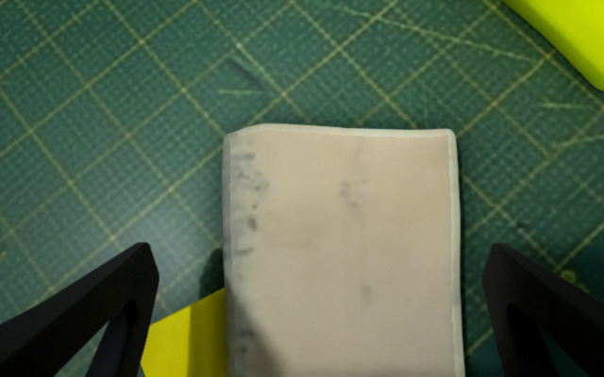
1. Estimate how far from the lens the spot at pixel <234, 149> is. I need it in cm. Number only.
12.9
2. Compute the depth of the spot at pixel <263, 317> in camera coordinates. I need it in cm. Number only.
11.7
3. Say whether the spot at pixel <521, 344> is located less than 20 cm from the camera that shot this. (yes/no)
yes
